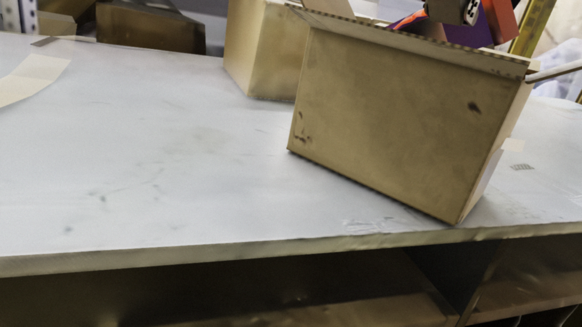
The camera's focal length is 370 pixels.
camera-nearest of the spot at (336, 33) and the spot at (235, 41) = The spot at (336, 33)
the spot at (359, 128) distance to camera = 35.8 cm
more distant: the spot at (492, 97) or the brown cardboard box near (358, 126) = The brown cardboard box near (358, 126)
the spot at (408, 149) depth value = 33.6 cm
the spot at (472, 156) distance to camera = 30.8 cm
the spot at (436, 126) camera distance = 31.7 cm
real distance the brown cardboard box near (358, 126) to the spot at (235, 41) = 37.0 cm
